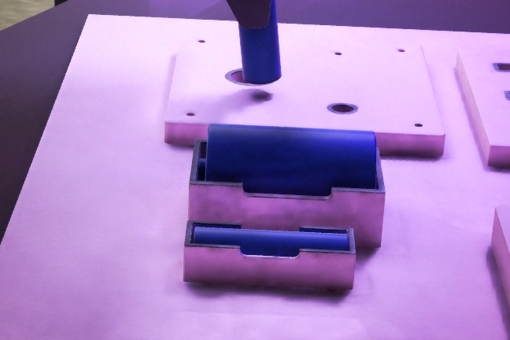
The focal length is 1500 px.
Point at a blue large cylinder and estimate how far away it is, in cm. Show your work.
Location: (273, 158)
Edge pixels: (206, 156), (376, 164)
Size in pixels = √((376 - 206)² + (164 - 156)²) = 170 px
True size ≈ 5.8 cm
Distance = focal length × true size / size in pixels = 1500 × 5.8 / 170 = 51.2 cm
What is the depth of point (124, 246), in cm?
50.4
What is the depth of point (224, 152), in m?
0.508
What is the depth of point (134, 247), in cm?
50.4
